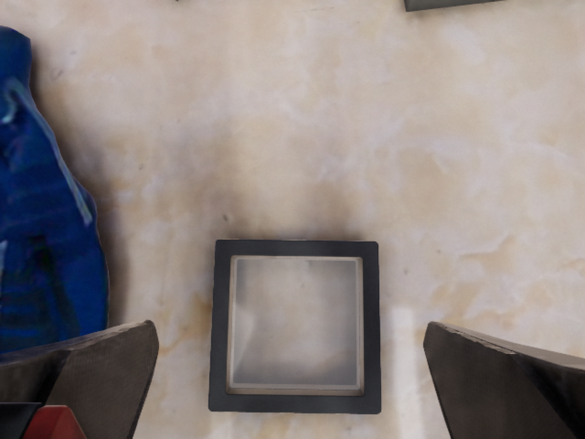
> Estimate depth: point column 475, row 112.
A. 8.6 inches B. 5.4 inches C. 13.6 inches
A. 8.6 inches
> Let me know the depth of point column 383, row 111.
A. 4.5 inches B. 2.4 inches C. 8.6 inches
C. 8.6 inches
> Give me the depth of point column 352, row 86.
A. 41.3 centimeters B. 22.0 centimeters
B. 22.0 centimeters
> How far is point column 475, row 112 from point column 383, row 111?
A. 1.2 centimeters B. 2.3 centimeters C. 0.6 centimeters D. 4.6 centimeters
D. 4.6 centimeters
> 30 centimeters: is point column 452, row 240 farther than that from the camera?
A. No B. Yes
A. No
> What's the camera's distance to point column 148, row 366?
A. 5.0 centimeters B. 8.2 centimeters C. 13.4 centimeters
C. 13.4 centimeters
